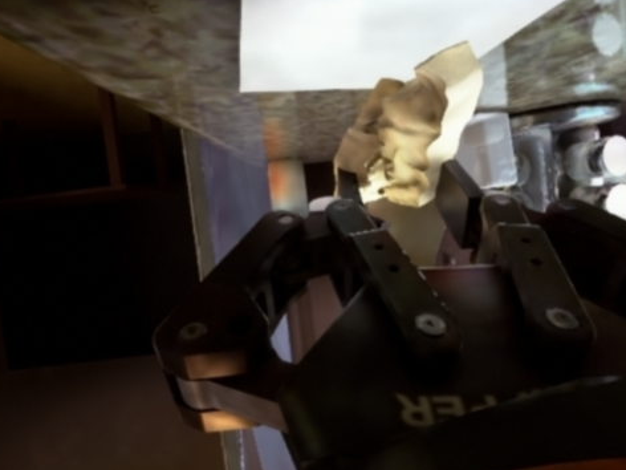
(1) How wide is the crumpled tissue where the fingers would close on it?
[A] 42mm
[B] 10mm
[C] 21mm
Solution: A
